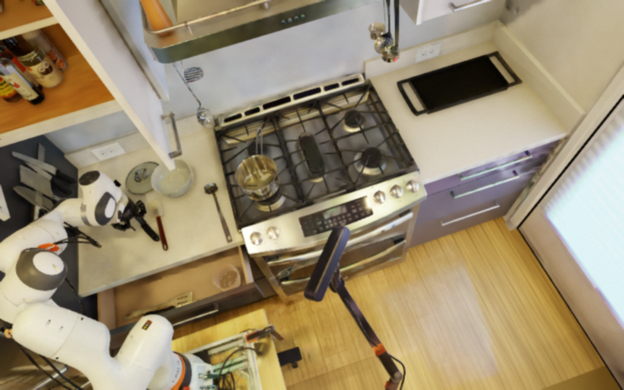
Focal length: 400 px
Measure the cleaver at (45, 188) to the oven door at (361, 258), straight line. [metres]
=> 1.45
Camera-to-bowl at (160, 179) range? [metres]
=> 1.77
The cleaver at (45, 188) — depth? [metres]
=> 1.55
